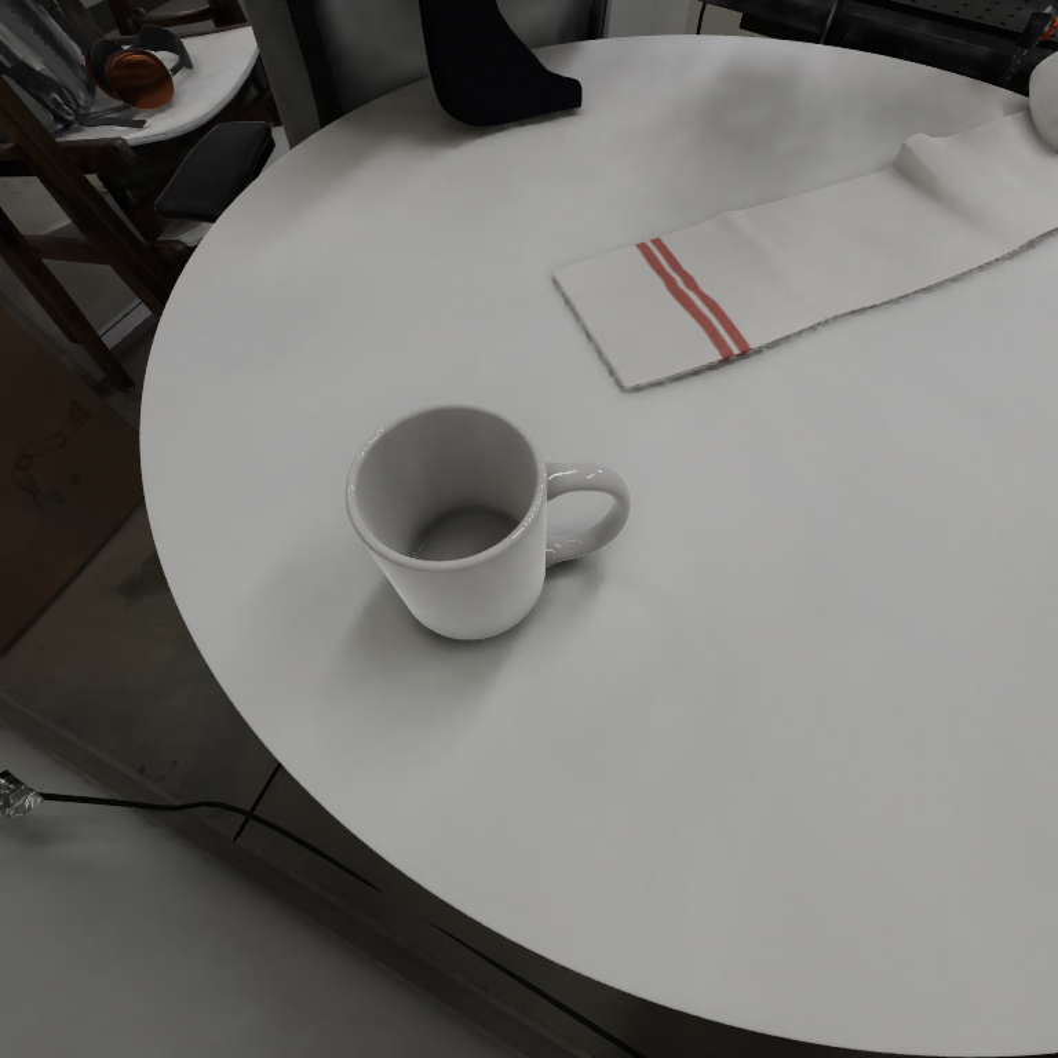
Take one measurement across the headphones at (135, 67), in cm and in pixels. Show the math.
Actual size ≈ 17.2 cm
Opposite edges: (108, 95), (172, 31)
Size in pixels = sqrt((172 - 108)^2 + (95 - 31)^2) = 91 px
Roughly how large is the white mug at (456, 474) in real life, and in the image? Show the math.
Actual size ≈ 10.0 cm
Opposite edges: (403, 413), (544, 575)
Size in pixels = sqrt((544 - 403)^2 + (575 - 413)^2) = 215 px
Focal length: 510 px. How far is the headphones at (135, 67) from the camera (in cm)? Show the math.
Depth = focal length * actual size / size in pixels = 510 * 17.2 / 91 = 96.4 cm
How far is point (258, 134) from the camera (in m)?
0.73
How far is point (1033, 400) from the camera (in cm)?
34.0
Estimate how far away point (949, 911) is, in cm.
21.2
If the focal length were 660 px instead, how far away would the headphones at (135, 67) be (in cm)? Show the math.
Depth = focal length * actual size / size in pixels = 660 * 17.2 / 91 = 124.7 cm
